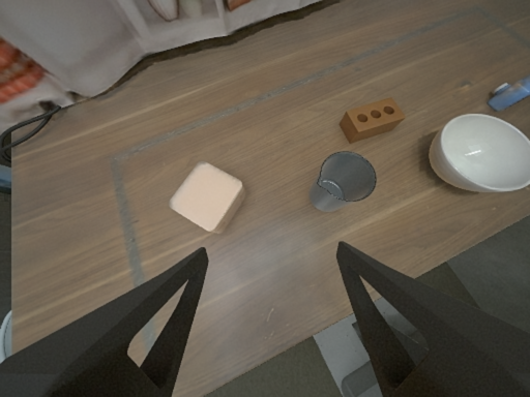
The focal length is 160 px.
the brown block at [362, 123]/the beige block at [206, 194] farther from lens:
the brown block
the beige block at [206, 194]_width:
102 millimeters
the measuring cup aperture needed:
75 millimeters
the brown block at [362, 123] width, estimated:
65 millimeters
